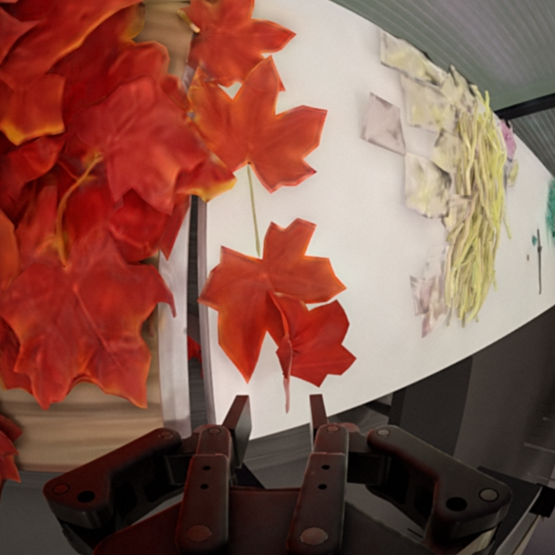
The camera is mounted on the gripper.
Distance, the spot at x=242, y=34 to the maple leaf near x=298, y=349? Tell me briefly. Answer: Close to 0.282 m.
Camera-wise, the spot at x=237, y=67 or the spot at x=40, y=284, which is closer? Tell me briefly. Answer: Closer: the spot at x=40, y=284
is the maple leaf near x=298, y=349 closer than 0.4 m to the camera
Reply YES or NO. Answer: YES
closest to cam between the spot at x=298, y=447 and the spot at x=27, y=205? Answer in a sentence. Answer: The spot at x=27, y=205 is the nearer one.
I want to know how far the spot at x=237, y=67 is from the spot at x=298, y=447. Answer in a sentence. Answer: The distance is about 1.268 m.
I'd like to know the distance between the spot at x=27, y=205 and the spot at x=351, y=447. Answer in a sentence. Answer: It's about 0.215 m.
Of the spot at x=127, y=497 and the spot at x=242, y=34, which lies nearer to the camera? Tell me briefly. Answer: The spot at x=127, y=497, by the look of it.
